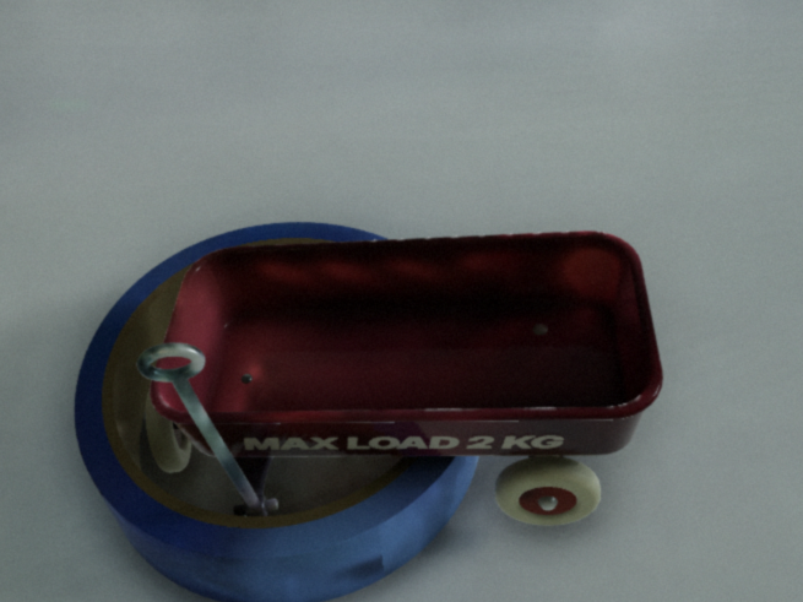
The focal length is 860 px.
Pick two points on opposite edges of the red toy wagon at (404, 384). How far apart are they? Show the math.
Real size: about 10.0 cm
Endpoints: (147, 396), (663, 373)
Apparent size = sqrt((663 - 147)^2 + (396 - 373)^2) = 517 px
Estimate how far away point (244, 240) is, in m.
0.228
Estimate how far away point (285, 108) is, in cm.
31.0
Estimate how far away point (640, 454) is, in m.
0.204
